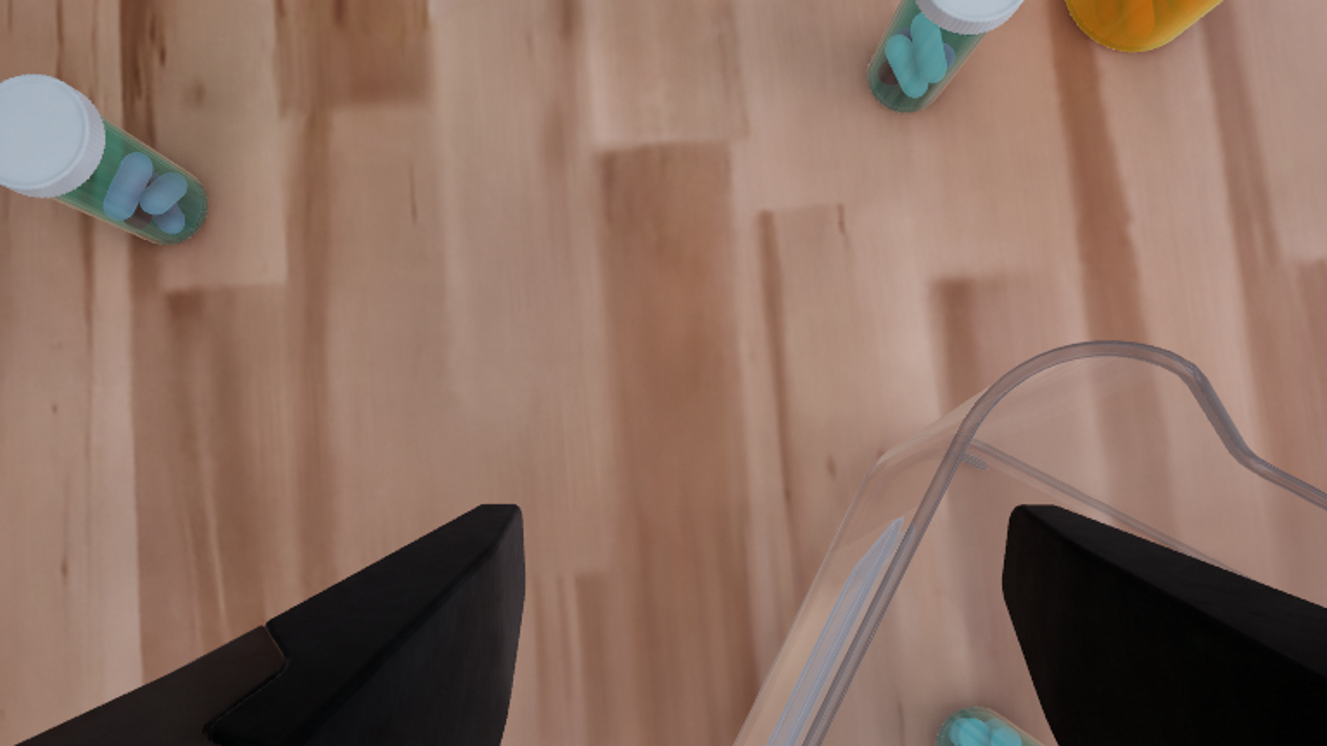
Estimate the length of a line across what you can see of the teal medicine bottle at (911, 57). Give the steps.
True span ≈ 2.2 cm
Endpoints: (879, 41), (952, 77)
Span in pixels = √((952 - 879)² + (77 - 41)²) = 81 px
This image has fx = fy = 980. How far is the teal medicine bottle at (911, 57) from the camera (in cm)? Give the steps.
Distance from the camera = focal length × true span / span in pixels = 980 × 2.2 / 81 = 26.6 cm
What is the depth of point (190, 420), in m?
0.27
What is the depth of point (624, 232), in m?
0.28
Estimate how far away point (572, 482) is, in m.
0.27
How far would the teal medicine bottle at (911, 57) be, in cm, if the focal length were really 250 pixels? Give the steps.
Distance from the camera = focal length × true span / span in pixels = 250 × 2.2 / 81 = 6.8 cm
